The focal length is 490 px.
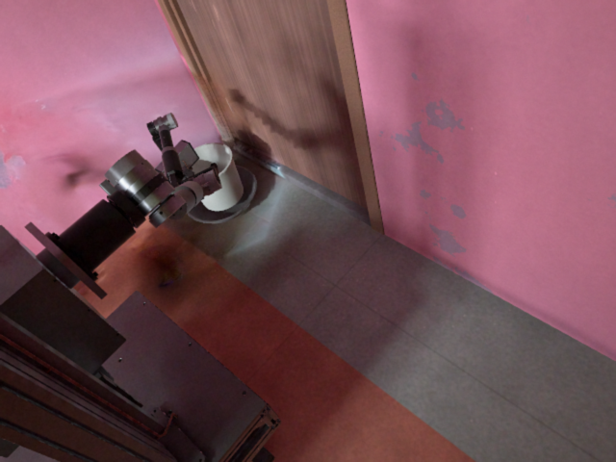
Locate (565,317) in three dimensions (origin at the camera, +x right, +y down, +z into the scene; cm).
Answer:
(71.7, 24.0, 137.3)

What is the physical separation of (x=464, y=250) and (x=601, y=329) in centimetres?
40.9

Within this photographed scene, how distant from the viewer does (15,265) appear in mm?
850

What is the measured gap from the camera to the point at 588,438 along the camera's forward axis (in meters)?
1.258

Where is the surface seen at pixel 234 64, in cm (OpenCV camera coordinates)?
(-26.2, -59.4, 175.4)

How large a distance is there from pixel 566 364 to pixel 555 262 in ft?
1.117

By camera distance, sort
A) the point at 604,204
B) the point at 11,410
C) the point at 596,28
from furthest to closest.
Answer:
the point at 604,204, the point at 596,28, the point at 11,410

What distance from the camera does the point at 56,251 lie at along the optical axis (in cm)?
87.4

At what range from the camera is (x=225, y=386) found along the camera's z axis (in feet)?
3.812

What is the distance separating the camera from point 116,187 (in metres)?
1.001

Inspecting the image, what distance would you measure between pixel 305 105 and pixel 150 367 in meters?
0.927

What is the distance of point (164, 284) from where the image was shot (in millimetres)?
1873

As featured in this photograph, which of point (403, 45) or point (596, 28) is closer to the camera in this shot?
point (596, 28)

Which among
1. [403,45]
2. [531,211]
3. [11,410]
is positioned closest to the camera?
[11,410]

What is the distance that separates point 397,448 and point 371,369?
0.773 ft

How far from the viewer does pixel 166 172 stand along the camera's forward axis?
1.472m

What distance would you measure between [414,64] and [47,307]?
35.11 inches

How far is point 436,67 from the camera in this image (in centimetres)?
106.4

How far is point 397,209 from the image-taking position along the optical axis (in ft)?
5.252

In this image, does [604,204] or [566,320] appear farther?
[566,320]

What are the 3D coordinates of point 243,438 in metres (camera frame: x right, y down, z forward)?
(-0.144, 0.466, 1.107)

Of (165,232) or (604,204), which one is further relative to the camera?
(165,232)

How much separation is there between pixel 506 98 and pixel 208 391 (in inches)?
36.25
